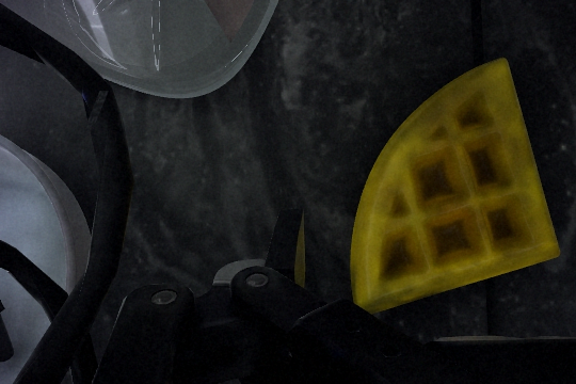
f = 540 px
The yellow wedge is approximately 6.9 cm in width.
Seen from the camera, the yellow wedge lies at a depth of 20.6 cm.
